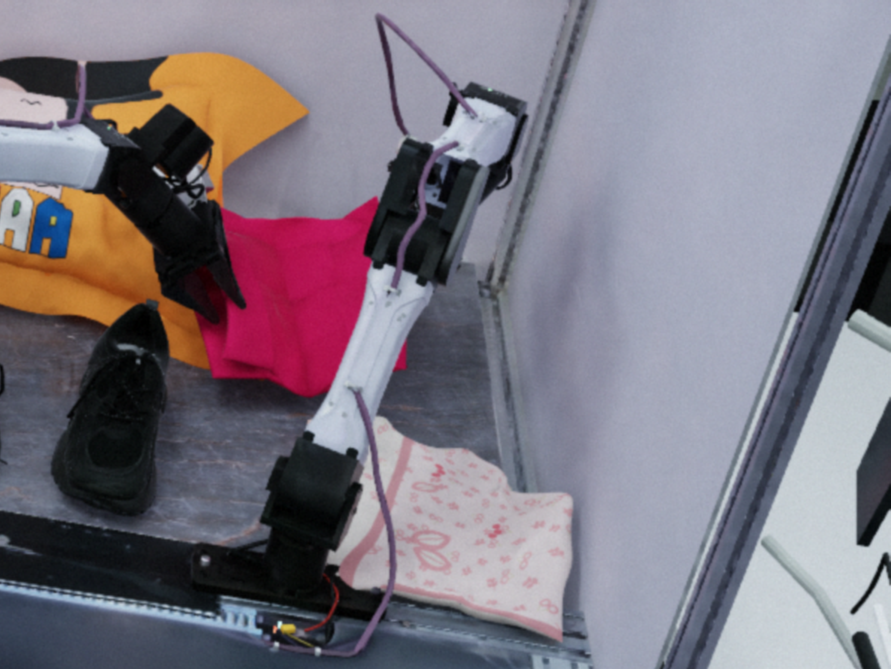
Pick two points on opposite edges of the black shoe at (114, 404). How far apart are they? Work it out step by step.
Real size ≈ 9.1 cm
Endpoints: (77, 400), (163, 410)
Apparent size = √((163 - 77)² + (410 - 400)²) = 87 px
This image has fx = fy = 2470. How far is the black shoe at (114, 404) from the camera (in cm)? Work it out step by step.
Distance = focal length · real size / apparent size = 2470 · 9.1 / 87 = 258.4 cm
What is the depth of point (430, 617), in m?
2.510
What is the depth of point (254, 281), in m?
2.762
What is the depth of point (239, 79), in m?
3.011
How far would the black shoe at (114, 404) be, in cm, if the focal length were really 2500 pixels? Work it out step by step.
Distance = focal length · real size / apparent size = 2500 · 9.1 / 87 = 261.5 cm
